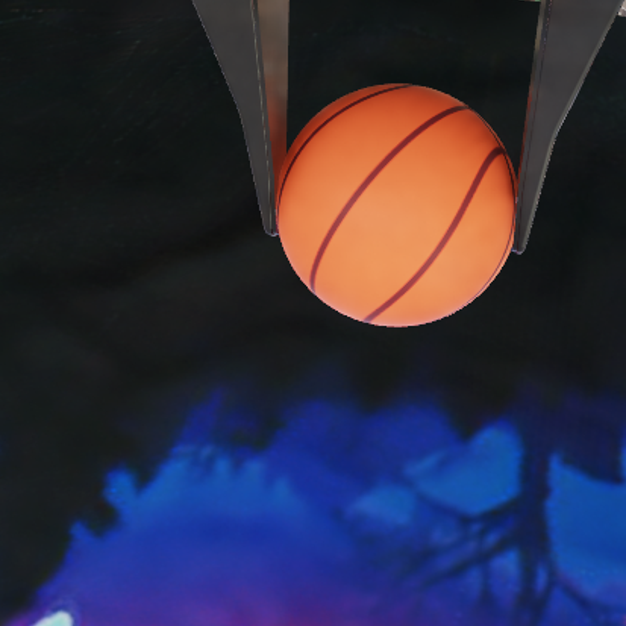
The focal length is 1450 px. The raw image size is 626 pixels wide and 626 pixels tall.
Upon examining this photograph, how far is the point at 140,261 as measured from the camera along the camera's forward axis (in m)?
0.78

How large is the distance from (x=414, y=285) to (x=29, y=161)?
0.51 metres

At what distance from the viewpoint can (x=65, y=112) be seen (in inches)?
33.27

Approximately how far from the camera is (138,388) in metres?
0.73

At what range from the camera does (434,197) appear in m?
0.35

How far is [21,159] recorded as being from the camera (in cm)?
82.6

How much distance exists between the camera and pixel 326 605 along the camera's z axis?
666 millimetres

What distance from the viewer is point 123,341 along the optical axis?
0.75 metres

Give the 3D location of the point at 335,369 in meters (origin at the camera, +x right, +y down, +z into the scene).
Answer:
(0.011, 0.028, 0.737)

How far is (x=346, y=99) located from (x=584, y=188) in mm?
437

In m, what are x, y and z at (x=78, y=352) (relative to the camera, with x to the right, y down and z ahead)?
(-0.121, 0.020, 0.749)

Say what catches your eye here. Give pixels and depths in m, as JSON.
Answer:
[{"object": "small orange basketball", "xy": [363, 190], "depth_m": 0.347}]

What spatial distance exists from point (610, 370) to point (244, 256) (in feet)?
0.66

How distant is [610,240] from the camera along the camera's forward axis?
0.77m
